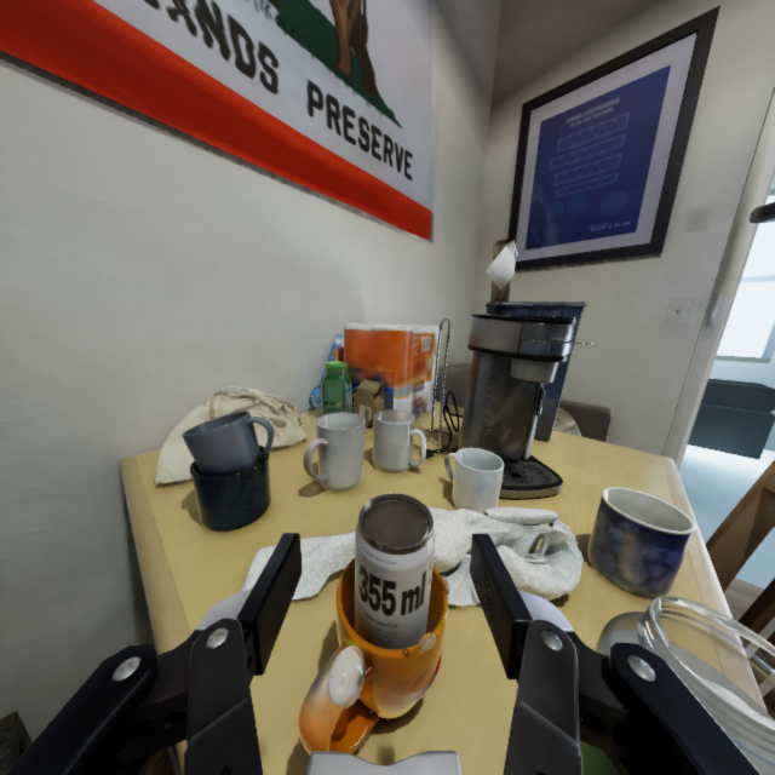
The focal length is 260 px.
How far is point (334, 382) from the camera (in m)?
0.689
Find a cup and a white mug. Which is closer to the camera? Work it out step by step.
Cup: pixel (629, 554), depth ~ 29.1 cm
White mug: pixel (483, 465), depth ~ 46.0 cm
Comparison: 29.1 < 46.0
Closer: cup
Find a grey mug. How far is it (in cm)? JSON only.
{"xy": [223, 454], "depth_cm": 35.2}
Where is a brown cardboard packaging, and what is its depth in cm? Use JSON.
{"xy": [500, 280], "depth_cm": 59.2}
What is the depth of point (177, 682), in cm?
6.6
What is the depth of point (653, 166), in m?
1.060
